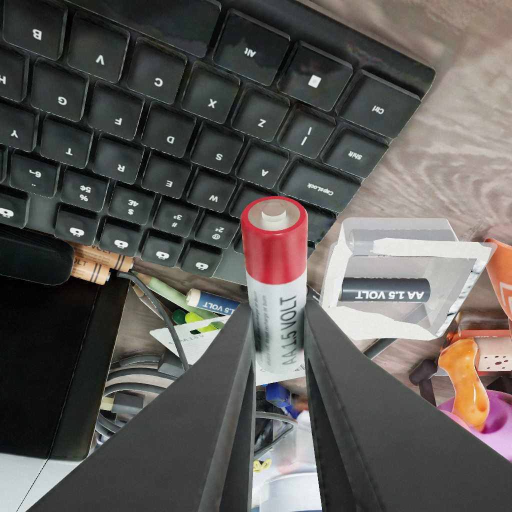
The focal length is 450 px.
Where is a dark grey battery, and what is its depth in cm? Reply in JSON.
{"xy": [412, 287], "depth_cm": 24.5}
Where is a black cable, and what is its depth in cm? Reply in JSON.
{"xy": [172, 362], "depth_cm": 30.3}
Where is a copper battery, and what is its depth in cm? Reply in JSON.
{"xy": [102, 271], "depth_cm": 22.8}
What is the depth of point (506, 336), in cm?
28.6
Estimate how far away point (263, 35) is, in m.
0.140
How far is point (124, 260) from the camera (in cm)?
23.5
